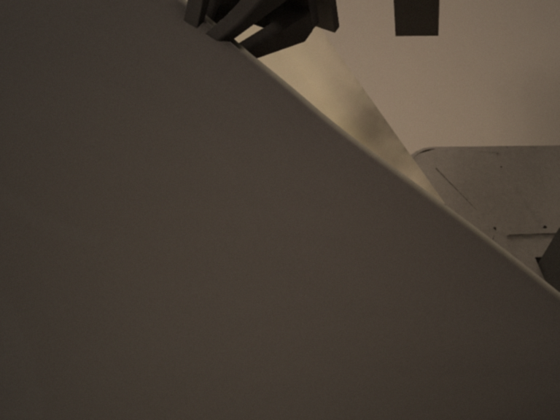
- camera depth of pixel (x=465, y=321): 31 centimeters
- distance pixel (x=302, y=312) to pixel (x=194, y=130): 11 centimeters
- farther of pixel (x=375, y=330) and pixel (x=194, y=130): pixel (x=194, y=130)
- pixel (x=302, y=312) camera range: 31 centimeters
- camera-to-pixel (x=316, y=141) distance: 36 centimeters
